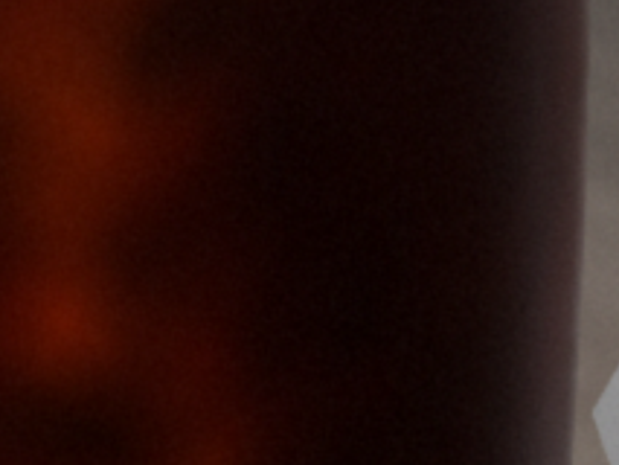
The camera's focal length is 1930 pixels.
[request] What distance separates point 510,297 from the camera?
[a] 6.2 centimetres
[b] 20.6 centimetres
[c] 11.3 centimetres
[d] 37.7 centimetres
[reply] [a]
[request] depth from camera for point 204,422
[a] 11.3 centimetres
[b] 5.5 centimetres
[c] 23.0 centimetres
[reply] [b]
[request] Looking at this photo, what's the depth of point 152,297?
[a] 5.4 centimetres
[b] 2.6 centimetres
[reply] [a]
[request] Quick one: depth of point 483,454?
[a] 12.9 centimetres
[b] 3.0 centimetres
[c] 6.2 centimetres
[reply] [c]
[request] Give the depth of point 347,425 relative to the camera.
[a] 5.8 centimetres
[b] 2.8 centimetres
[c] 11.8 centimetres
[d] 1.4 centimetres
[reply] [a]
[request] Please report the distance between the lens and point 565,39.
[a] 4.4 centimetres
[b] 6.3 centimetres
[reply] [b]
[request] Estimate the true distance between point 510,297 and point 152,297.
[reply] 1.3 centimetres
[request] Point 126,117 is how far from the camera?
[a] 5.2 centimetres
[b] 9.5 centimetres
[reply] [a]
